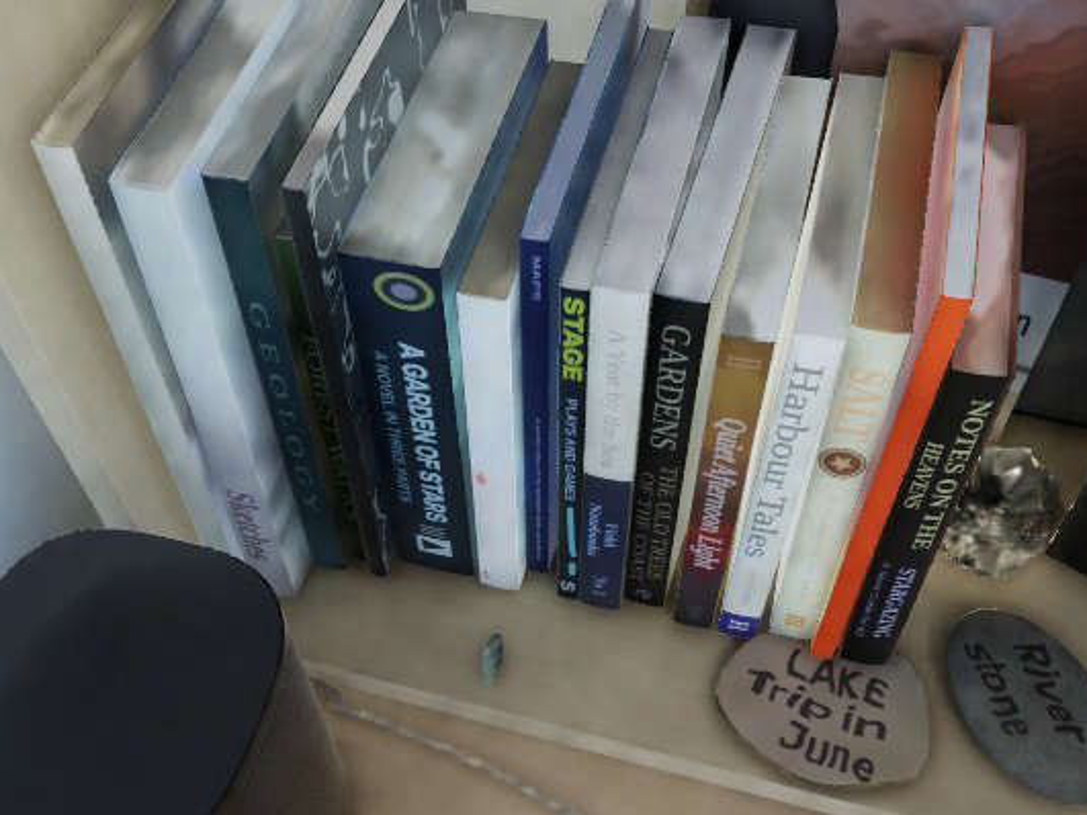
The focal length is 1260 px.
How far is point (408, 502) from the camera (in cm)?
56.9
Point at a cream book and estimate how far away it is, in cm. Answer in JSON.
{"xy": [901, 142], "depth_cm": 45.3}
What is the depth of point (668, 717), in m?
0.555
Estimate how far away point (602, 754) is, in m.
0.567
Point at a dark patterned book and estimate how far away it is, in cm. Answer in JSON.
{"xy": [377, 87], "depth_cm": 45.6}
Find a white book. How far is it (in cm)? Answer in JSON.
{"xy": [502, 439], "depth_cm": 50.3}
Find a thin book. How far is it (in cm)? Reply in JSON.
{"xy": [590, 252], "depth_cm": 43.6}
